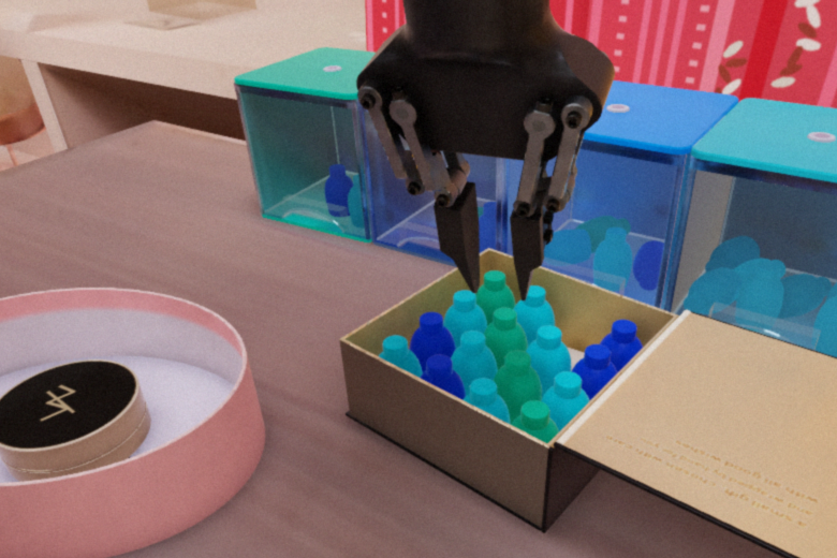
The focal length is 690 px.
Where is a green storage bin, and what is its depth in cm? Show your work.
Position in the image: (316, 158)
Opposite edges: (302, 226), (304, 52)
Span in the image = sqrt((304 - 302)^2 + (226 - 52)^2) = 174 px
Physical span ≈ 14.9 cm
Depth = focal length * physical span / span in the image = 690 * 14.9 / 174 = 59.1 cm
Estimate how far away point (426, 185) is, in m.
0.280
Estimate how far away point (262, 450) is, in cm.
36.8
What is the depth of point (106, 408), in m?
0.357
